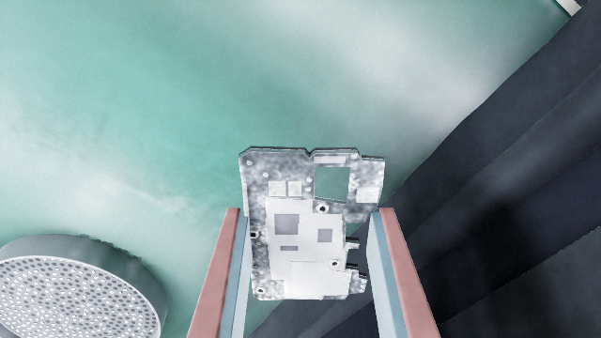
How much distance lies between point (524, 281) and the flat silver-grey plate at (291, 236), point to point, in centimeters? 9
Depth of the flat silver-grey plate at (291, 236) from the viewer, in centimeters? 15
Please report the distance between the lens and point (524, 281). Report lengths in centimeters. 16
